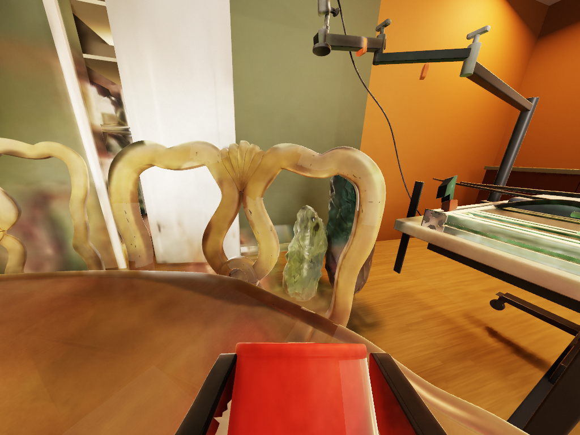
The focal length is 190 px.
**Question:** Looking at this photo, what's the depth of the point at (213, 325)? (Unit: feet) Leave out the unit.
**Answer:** 0.6

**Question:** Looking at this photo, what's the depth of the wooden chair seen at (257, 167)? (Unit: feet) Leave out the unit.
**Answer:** 1.1

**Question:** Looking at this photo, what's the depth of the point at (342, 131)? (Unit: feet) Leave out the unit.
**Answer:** 5.6

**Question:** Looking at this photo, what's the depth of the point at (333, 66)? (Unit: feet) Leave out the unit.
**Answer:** 5.0

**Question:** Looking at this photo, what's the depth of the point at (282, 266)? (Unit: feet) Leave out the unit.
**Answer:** 5.4

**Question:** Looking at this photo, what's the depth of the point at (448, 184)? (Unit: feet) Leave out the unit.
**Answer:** 1.2

